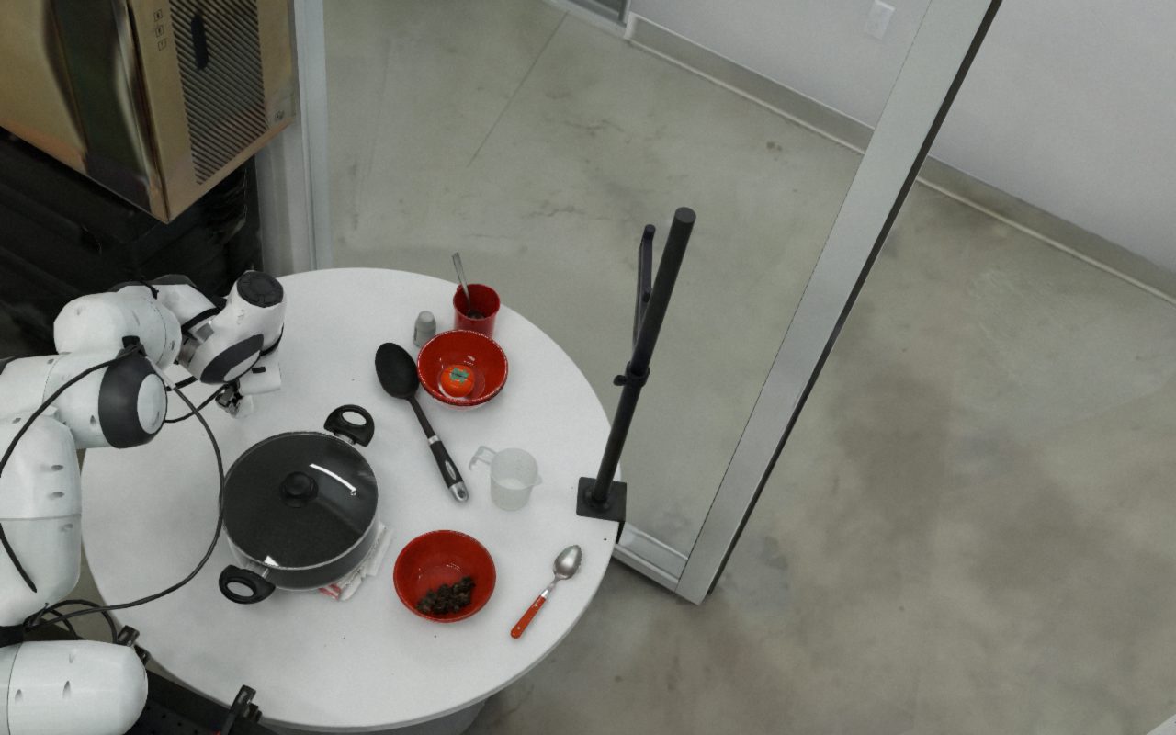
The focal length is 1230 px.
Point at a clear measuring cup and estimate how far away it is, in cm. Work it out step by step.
Pixel: (516, 466)
Opposite edges: (479, 445), (530, 496)
Size in the image = √((530 − 479)² + (496 − 445)²) = 72 px
True size ≈ 12.0 cm
Distance = focal length × true size ÷ size in the image = 1230 × 12.0 ÷ 72 = 205.0 cm
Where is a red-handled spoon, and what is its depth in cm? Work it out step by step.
Pixel: (563, 562)
Opposite edges: (517, 638), (578, 546)
Size in the image = √((578 − 517)² + (638 − 546)²) = 110 px
True size ≈ 18.9 cm
Distance = focal length × true size ÷ size in the image = 1230 × 18.9 ÷ 110 = 211.3 cm
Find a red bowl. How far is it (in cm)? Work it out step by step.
Pixel: (448, 566)
Opposite edges: (393, 576), (495, 576)
Size in the image = 495 − 393 = 102 px
True size ≈ 16.2 cm
Distance = focal length × true size ÷ size in the image = 1230 × 16.2 ÷ 102 = 195.4 cm
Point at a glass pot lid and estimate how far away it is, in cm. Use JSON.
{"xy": [302, 487], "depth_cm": 187.8}
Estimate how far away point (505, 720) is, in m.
2.629
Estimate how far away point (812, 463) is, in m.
3.140
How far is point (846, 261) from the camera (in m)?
1.907
